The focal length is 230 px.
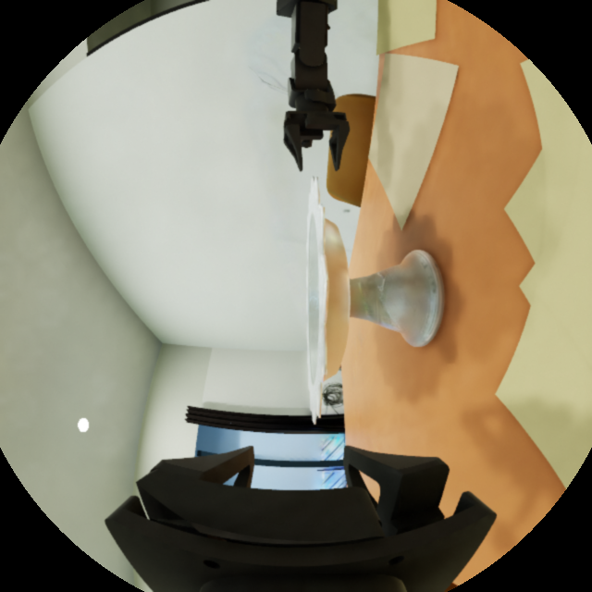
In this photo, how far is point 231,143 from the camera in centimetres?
97.0

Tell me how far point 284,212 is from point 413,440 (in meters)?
1.294

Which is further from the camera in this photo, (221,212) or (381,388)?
(221,212)

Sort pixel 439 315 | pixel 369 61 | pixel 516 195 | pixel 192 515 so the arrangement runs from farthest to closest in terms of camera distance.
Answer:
1. pixel 369 61
2. pixel 439 315
3. pixel 516 195
4. pixel 192 515

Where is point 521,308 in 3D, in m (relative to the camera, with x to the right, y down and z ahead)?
(0.178, 0.010, 0.118)

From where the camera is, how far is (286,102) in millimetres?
806

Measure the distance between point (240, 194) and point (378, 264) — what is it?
3.375 ft

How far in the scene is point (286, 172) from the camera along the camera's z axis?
111.1 centimetres

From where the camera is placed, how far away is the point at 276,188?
1187 mm

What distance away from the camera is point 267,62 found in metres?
0.639

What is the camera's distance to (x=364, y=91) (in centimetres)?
73.5

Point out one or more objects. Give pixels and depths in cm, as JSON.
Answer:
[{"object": "pedestal dish", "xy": [399, 309], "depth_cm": 26.6}, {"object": "napkin", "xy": [416, 126], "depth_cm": 24.1}]

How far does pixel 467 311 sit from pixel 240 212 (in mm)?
1340

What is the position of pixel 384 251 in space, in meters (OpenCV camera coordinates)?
(0.184, -0.093, 0.446)

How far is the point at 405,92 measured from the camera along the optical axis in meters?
0.239

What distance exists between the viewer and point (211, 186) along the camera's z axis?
1.160 metres

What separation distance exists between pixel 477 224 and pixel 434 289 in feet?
0.320

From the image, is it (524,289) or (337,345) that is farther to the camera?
(337,345)
